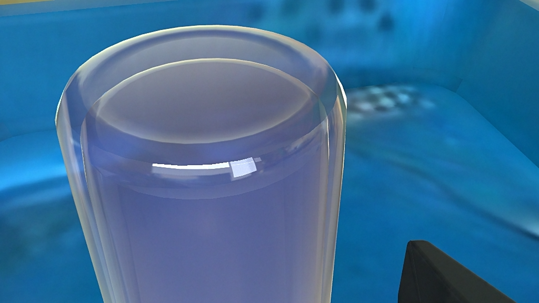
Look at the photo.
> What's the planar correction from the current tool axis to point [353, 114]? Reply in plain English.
The sideways and vertical offset from the gripper's axis to point [353, 114] is 0.070 m to the right and 0.090 m down.
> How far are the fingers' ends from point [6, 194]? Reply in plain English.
About 0.233 m straight-line.
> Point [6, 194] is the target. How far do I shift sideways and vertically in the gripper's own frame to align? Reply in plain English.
To line the gripper up with point [6, 194] in its own frame, it should move 0.133 m to the left and 0.100 m down.
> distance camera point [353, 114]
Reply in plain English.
Roughly 0.338 m from the viewpoint.
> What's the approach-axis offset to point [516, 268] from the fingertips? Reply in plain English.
0.114 m in the pointing direction.
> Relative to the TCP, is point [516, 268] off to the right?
Yes.
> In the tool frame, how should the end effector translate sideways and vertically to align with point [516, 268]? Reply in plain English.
Shift 0.130 m to the right and 0.108 m down.
